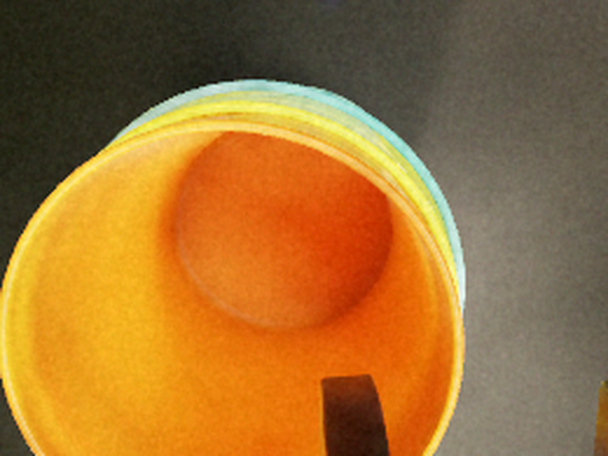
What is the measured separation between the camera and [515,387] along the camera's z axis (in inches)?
13.14

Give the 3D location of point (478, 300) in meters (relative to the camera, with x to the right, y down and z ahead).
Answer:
(0.046, 0.019, 0.329)

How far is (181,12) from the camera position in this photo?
31.6cm

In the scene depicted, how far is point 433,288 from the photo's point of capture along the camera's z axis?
0.735 ft

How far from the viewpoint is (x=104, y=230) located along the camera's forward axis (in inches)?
9.63

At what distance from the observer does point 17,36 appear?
0.321 m

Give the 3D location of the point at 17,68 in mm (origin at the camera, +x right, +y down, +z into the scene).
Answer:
(-74, -41, 323)

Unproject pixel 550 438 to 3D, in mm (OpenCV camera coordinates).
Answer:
(67, 57, 337)

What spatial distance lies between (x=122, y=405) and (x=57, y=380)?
19mm

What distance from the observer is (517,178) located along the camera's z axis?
320mm

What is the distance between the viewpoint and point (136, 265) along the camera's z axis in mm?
268

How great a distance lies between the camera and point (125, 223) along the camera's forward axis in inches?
10.10

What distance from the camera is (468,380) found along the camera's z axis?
1.097 feet
